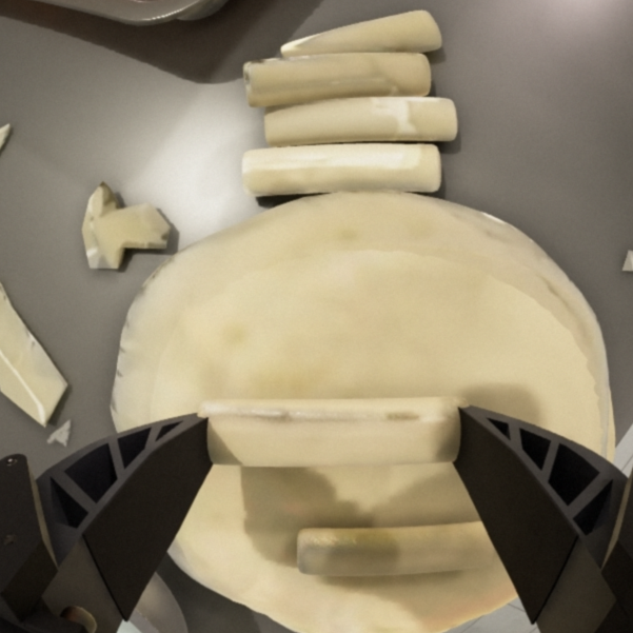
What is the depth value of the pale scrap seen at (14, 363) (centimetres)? 18.3
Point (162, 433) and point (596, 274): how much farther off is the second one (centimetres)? 6.8
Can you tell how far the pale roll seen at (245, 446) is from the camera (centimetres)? 10.7
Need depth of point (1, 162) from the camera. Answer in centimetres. 18.0
